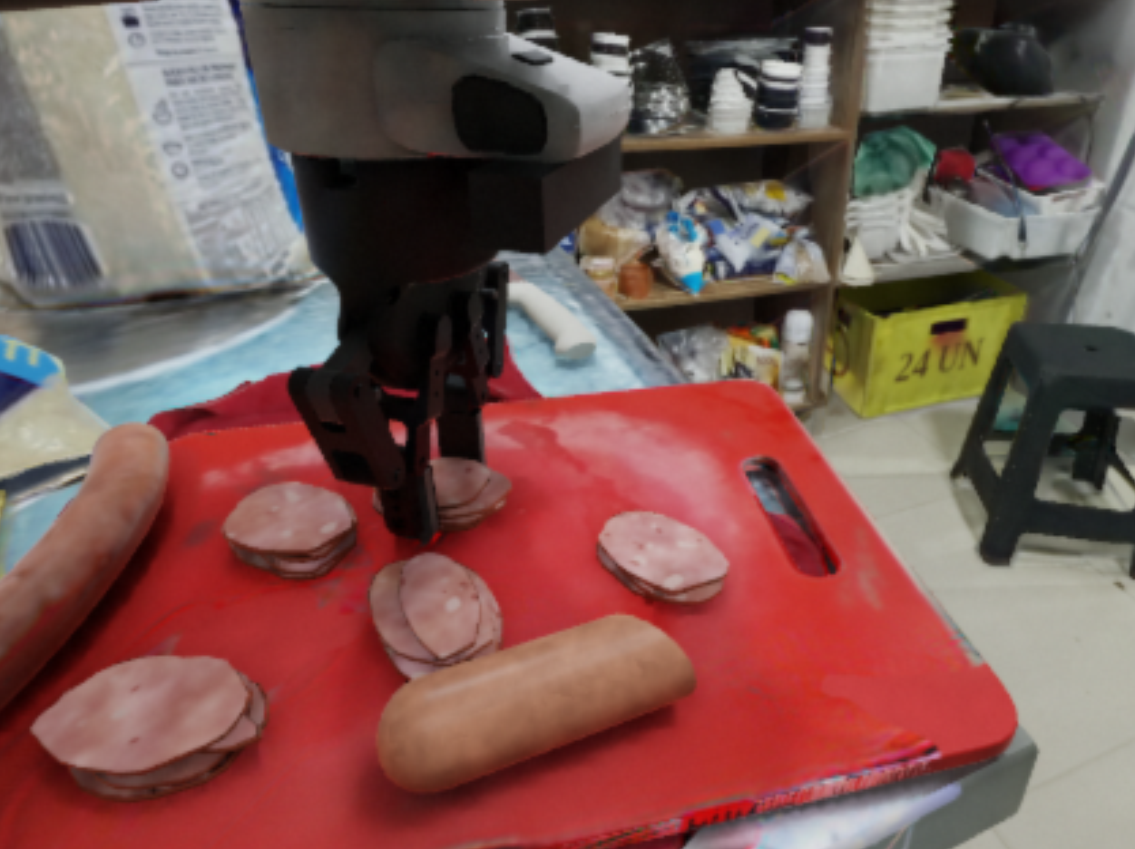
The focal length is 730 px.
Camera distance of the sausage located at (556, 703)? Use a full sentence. The distance from the camera to the sausage located at (556, 703) comes out to 225 millimeters.
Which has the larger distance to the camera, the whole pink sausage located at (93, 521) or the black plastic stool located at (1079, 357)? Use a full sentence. When the whole pink sausage located at (93, 521) and the black plastic stool located at (1079, 357) are compared by camera distance, the farther is the black plastic stool.
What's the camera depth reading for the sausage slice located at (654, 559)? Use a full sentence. Measured from the camera, the sausage slice located at (654, 559) is 307 millimeters away.
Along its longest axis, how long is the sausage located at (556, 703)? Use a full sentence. Physically, the sausage located at (556, 703) is about 94 millimeters in length.
